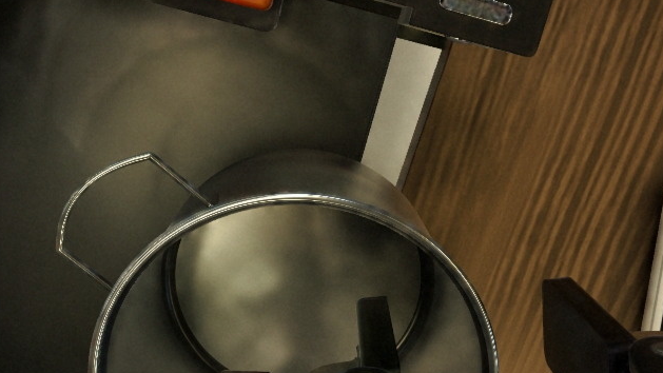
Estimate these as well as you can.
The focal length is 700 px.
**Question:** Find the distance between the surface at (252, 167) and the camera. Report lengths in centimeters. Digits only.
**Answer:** 19.8

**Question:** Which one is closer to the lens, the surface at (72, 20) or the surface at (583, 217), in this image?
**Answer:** surface at (72, 20)

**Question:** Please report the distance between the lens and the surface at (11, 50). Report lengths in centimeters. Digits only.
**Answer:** 21.0

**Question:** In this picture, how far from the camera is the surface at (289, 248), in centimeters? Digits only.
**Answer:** 22.6

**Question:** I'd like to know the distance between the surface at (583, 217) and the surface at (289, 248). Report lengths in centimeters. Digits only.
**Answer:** 11.4

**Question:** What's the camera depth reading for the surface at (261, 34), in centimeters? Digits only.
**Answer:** 21.1

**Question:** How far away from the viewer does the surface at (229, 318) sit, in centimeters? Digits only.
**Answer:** 23.2

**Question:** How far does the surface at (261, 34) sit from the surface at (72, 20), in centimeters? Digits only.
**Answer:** 5.7

